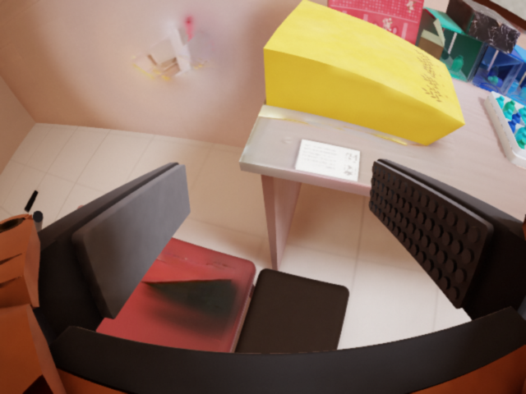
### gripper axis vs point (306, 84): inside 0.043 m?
nope

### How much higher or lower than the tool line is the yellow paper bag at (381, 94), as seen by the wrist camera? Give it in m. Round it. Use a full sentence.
In the eye-in-hand camera, the up/down gap between the gripper's aim and the yellow paper bag at (381, 94) is 0.06 m up.

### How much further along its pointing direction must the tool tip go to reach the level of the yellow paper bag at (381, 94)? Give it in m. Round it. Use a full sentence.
The yellow paper bag at (381, 94) lies ahead of the gripper tips, along the gripper axis, by 0.22 m.

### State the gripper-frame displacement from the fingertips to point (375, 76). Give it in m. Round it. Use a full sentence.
To land the fingertips on point (375, 76), translate the gripper 0.13 m to the right, 0.08 m up and 0.22 m forward.

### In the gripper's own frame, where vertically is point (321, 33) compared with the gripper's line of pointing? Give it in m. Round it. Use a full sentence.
In the end effector frame, the vertical misalignment between the approach axis and point (321, 33) is 0.16 m up.

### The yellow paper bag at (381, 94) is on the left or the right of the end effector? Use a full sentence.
The side of the gripper that the yellow paper bag at (381, 94) is on is the right.

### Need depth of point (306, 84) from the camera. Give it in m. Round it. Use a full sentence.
Point (306, 84) is at a depth of 0.33 m.

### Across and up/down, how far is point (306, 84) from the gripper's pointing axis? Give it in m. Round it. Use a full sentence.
The in-plane displacement from the gripper axis to point (306, 84) amounts to 0.05 m to the right and 0.07 m up.

